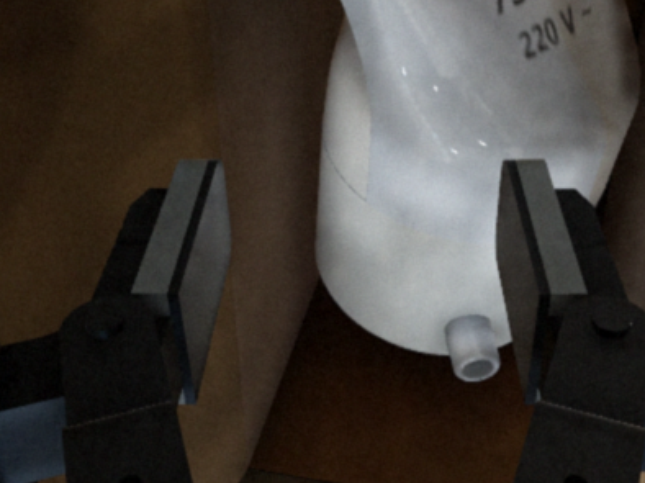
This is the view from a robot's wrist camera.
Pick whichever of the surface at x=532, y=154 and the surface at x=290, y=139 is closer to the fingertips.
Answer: The surface at x=532, y=154
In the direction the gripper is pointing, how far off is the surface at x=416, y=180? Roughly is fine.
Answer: 9 cm
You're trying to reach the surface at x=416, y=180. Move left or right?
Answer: Right
